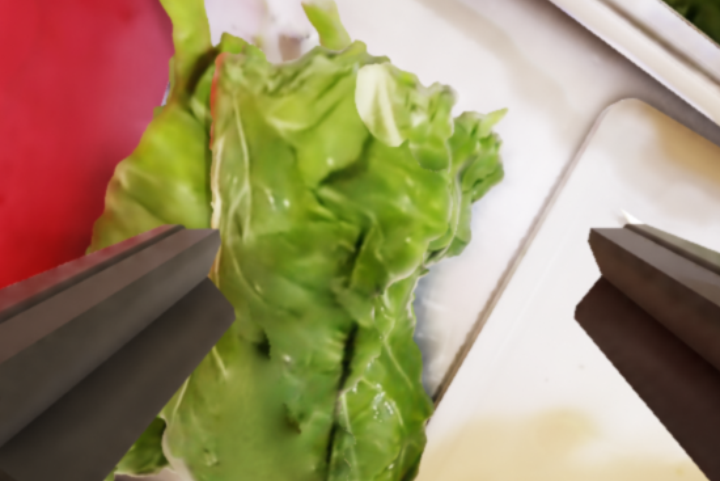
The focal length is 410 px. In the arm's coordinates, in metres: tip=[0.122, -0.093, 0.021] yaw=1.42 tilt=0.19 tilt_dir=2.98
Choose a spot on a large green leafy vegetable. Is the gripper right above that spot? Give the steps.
Large green leafy vegetable: at (341, 248)
Spot straight below the gripper: (404, 232)
Offset right in the image: about -0.027 m
Offset up in the image: about -0.006 m
Image right, in the arm's axes = (cos(yaw), sin(yaw)) = (cos(1.42), sin(1.42)) = (0.150, 0.989)
Image up, in the arm's axes = (-sin(yaw), cos(yaw)) = (-0.989, 0.150)
Move = offset right * image right + offset up * image up = -0.027 * (0.150, 0.989) + (-0.006) * (-0.989, 0.150) = (0.002, -0.028) m
Target = tip + move = (0.122, -0.093) + (0.002, -0.028) = (0.124, -0.121) m
Length of the move = sqrt(0.002^2 + (-0.028)^2) = 0.028 m
Lined up (within 0.02 m)? 0.028 >= 0.02, so no
